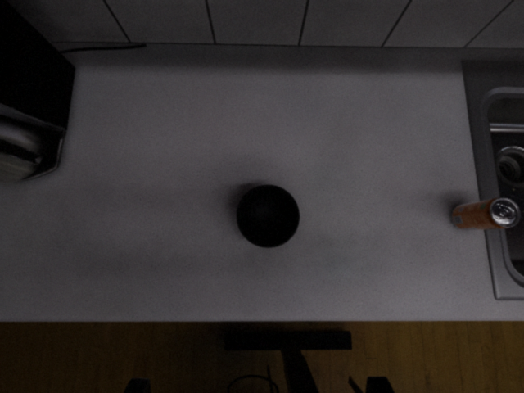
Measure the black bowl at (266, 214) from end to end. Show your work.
Real size ≈ 12.2 cm
Opposite edges: (268, 185), (268, 248)
Size in the image = 248 − 185 = 63 px
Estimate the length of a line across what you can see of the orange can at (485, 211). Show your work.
Real size ≈ 5.4 cm
Opposite edges: (484, 200), (487, 229)
Size in the image = √((487 − 484)² + (229 − 200)²) = 29 px
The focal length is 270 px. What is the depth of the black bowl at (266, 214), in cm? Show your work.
Distance from the camera = focal length × real size ÷ size in the image = 270 × 12.2 ÷ 63 = 52.3 cm
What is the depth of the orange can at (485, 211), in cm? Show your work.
Distance from the camera = focal length × real size ÷ size in the image = 270 × 5.4 ÷ 29 = 50.3 cm
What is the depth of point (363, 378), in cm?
132.4
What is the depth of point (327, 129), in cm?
62.3
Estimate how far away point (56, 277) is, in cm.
55.6
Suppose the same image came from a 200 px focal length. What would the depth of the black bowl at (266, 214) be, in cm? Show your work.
Distance from the camera = focal length × real size ÷ size in the image = 200 × 12.2 ÷ 63 = 38.7 cm
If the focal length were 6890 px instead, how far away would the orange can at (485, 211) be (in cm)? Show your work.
Distance from the camera = focal length × real size ÷ size in the image = 6890 × 5.4 ÷ 29 = 1283.0 cm
